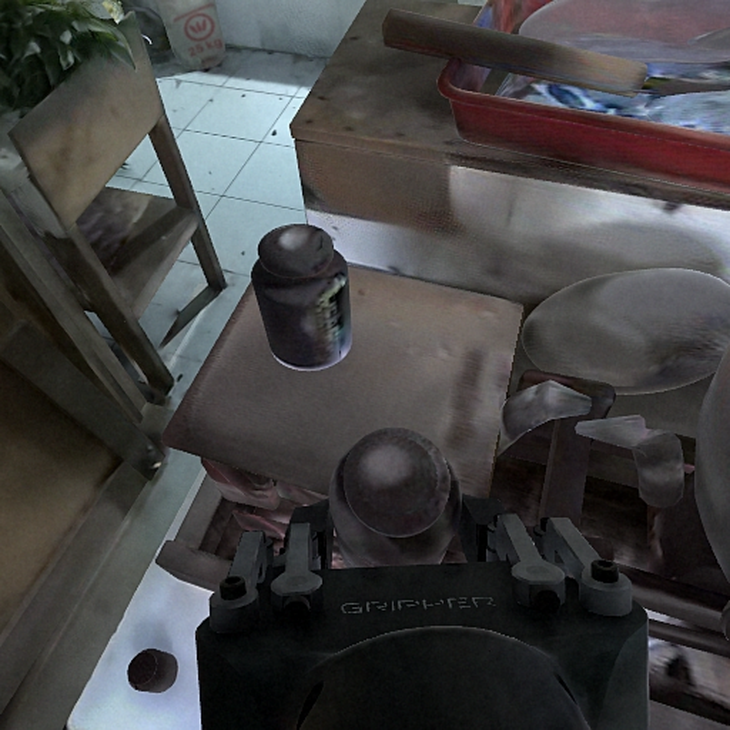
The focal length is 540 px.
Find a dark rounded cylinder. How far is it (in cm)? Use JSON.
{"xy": [411, 486], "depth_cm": 17.7}
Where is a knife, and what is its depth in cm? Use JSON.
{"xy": [551, 62], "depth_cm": 45.3}
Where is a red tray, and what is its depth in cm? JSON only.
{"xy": [686, 144], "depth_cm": 40.1}
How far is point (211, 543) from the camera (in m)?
0.435
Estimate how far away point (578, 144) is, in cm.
43.4
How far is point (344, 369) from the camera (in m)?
0.334
